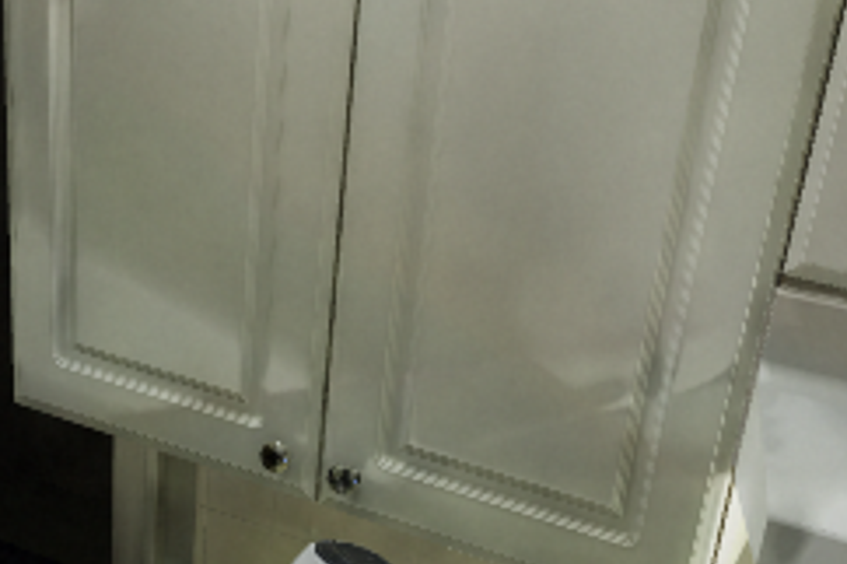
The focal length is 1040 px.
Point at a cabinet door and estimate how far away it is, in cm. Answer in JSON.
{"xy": [554, 352], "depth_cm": 86.2}
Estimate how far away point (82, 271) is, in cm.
102.3
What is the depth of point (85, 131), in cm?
97.4
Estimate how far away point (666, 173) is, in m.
0.787
